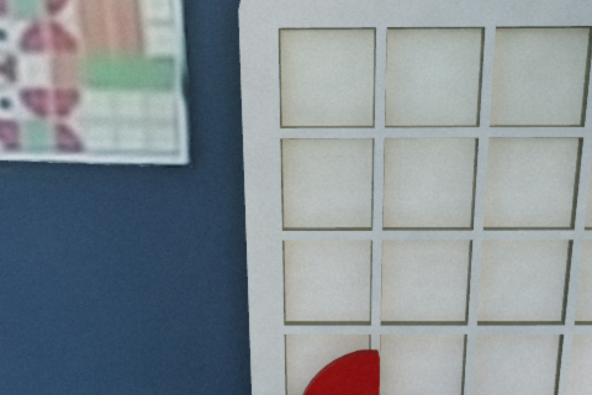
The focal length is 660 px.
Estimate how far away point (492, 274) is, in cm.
19.6
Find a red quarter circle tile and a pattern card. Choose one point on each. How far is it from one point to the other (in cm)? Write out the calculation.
Red quarter circle tile: at (354, 375), depth ≈ 19.8 cm
Pattern card: at (102, 40), depth ≈ 18.0 cm
Gap in the image plane ≈ 11.7 cm
Depth gap = 19.8 - 18.0 = 1.8 cm
Total distance = sqrt(gap in the image plane^2 + depth gap^2) = sqrt(11.7^2 + 1.8^2) = 11.8 cm
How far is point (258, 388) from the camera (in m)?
0.204
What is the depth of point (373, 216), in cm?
18.9
